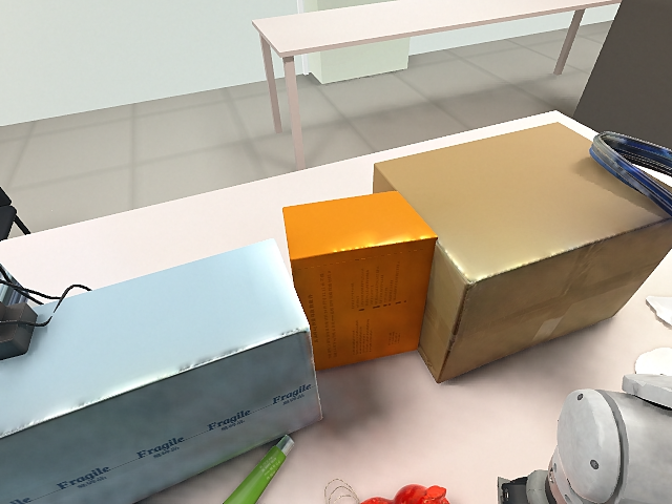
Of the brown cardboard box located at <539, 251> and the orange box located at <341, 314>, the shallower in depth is the brown cardboard box.
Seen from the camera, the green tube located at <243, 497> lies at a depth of 537 mm.
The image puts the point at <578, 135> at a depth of 711 mm.
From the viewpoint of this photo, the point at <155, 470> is 503 mm away.
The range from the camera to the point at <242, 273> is 489 mm.
